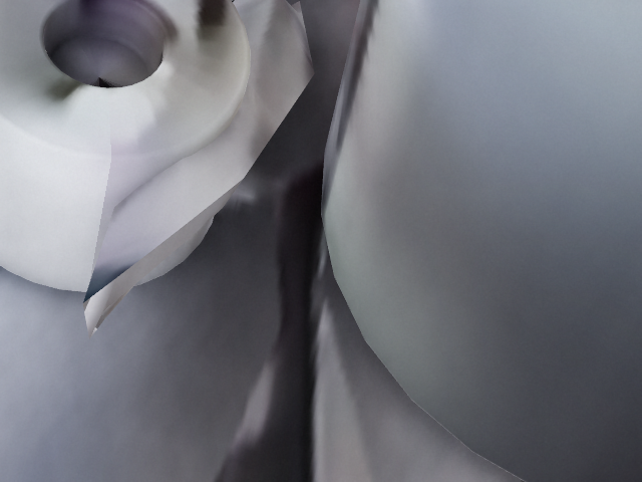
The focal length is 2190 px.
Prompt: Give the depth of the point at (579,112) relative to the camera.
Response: In camera coordinates, the point at (579,112) has a depth of 0.409 metres.

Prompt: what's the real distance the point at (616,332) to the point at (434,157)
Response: Between the point at (616,332) and the point at (434,157), the distance is 0.052 metres.

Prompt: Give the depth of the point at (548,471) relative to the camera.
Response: The z-distance from the camera to the point at (548,471) is 0.496 metres.

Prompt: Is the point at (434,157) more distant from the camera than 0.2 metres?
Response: yep

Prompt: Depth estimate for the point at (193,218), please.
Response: In this image, the depth of the point at (193,218) is roughly 0.486 metres.

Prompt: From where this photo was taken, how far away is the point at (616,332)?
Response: Along the camera's viewing axis, the point at (616,332) is 0.448 metres out.

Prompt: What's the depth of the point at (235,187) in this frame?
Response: Measured from the camera, the point at (235,187) is 0.495 metres away.

